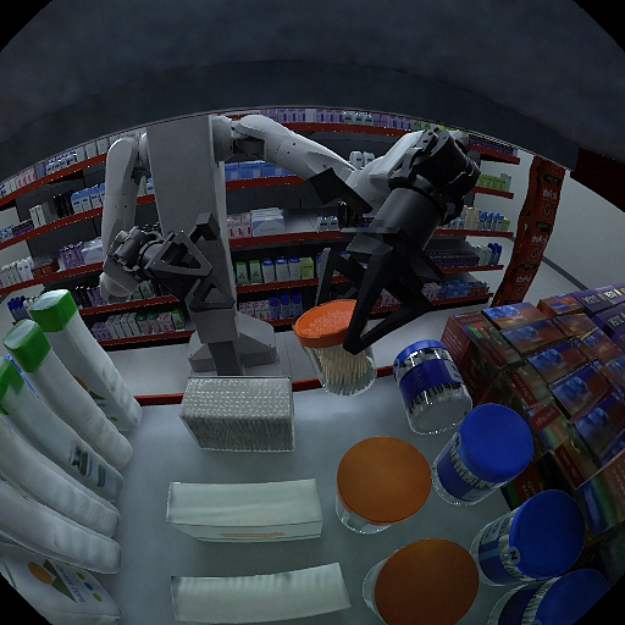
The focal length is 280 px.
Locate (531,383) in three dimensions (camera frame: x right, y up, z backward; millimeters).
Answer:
(215, -70, -210)

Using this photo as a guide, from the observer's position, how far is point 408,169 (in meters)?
0.225

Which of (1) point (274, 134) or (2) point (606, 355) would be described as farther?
(1) point (274, 134)

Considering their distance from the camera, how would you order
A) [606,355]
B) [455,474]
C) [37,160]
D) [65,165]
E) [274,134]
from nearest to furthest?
[37,160] < [455,474] < [606,355] < [274,134] < [65,165]

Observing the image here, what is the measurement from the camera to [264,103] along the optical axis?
0.136m

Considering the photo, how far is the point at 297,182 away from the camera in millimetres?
1516

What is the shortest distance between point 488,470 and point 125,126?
13.30 inches

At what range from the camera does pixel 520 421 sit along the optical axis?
0.178 m

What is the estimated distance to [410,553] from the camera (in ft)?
0.384

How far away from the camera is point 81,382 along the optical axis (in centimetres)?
20.2

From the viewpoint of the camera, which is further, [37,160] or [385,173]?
[385,173]

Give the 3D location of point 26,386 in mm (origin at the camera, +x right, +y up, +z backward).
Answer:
(-201, -52, -118)

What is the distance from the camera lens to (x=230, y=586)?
101 mm

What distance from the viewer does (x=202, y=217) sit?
0.402 meters

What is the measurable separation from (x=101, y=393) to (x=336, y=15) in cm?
32.7

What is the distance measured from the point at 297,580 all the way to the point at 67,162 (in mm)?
2110

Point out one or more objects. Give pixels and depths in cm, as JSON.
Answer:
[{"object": "cotton swab box", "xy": [205, 403], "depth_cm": 22.4}]

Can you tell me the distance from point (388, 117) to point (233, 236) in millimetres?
1199
